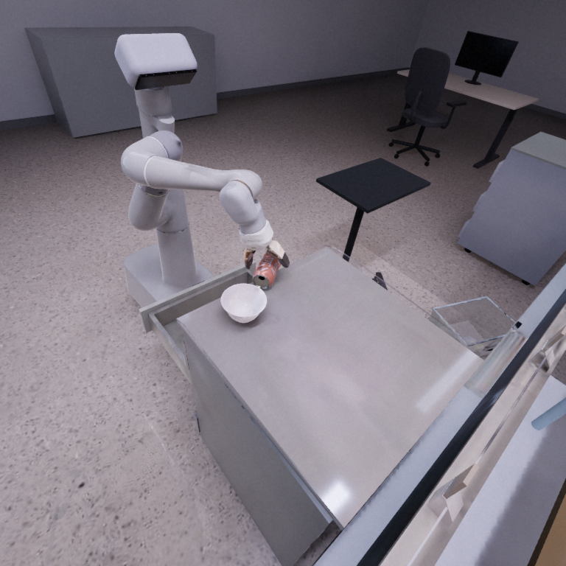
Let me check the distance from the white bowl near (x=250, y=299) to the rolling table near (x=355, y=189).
Best guess: 42.9 inches.
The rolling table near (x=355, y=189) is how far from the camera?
Approximately 70.3 inches.
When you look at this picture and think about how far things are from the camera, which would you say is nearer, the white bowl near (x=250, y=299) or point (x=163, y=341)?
Closer: the white bowl near (x=250, y=299)
